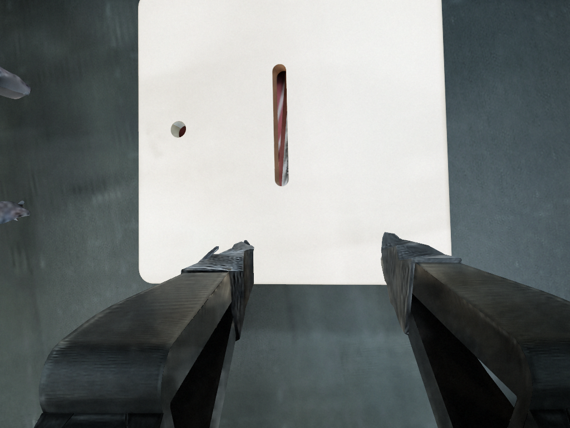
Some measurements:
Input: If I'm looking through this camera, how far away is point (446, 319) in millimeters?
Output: Approximately 97 millimeters.
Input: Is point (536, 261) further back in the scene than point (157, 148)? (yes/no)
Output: Yes.
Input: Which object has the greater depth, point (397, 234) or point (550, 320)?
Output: Point (397, 234).
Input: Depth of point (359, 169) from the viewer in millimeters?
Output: Approximately 203 millimeters.
